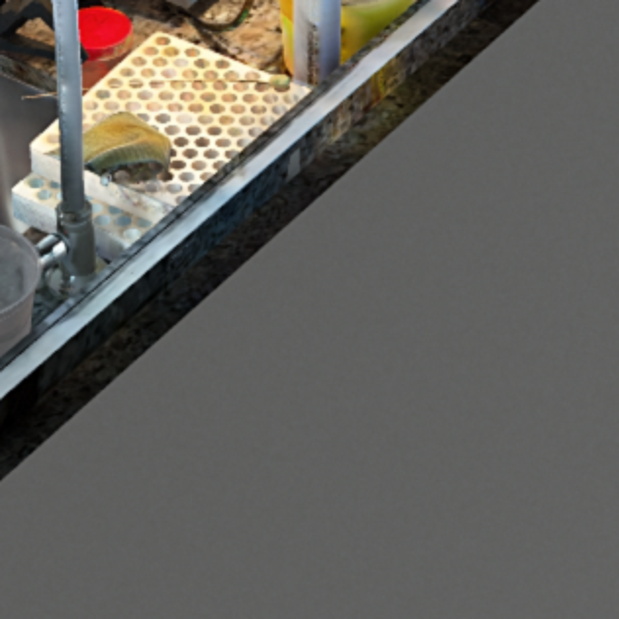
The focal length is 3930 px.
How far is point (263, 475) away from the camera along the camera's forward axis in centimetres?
315.0

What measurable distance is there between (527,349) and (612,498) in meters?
0.359

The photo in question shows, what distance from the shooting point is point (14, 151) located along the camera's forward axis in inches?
127.62

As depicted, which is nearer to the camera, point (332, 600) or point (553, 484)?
point (332, 600)

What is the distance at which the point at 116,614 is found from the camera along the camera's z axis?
3.025 meters

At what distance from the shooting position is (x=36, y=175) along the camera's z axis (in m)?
3.026

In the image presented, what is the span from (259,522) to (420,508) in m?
0.294

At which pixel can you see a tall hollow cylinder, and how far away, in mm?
[314, 10], 3033 mm

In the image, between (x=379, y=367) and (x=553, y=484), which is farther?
(x=553, y=484)

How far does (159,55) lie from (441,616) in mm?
712

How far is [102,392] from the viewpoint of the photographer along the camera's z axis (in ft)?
9.430

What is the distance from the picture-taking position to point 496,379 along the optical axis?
3470 mm

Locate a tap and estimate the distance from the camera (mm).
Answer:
(79, 226), 2922 mm

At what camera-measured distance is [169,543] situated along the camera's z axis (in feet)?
10.025

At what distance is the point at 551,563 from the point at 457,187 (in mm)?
611

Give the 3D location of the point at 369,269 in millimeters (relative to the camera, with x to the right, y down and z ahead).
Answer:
(48, -32, 3171)

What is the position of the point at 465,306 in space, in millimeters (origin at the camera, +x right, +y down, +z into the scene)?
(133, -3, 3356)

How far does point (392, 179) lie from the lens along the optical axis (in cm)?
314.5

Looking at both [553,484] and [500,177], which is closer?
[500,177]
